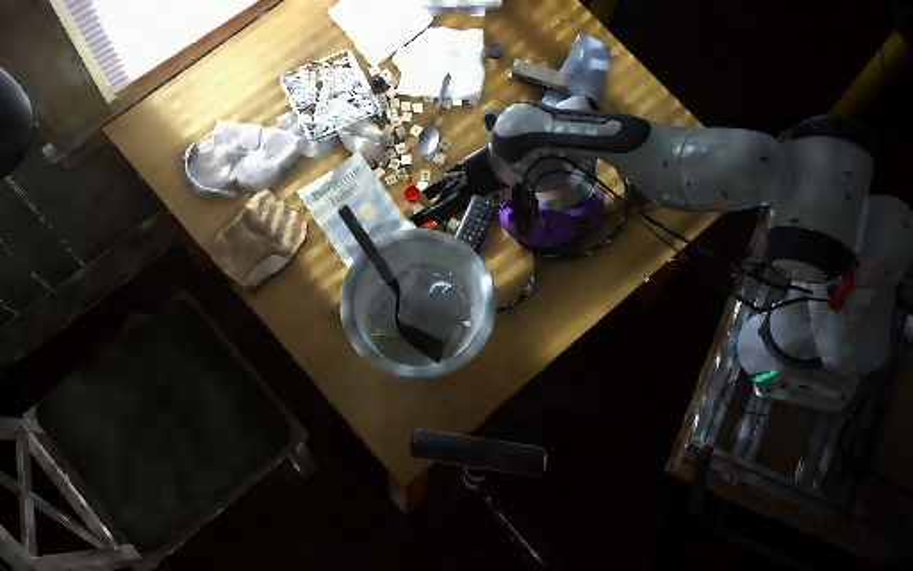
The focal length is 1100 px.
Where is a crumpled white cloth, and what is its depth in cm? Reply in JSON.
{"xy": [257, 170], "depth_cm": 207.7}
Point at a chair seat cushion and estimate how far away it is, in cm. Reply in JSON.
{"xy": [180, 457], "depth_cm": 217.8}
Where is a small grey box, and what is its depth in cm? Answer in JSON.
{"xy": [548, 81], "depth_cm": 213.5}
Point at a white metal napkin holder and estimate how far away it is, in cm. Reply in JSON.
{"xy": [329, 91], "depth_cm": 211.3}
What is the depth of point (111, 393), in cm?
221.0
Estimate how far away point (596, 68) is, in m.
2.182
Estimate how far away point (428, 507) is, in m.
2.651
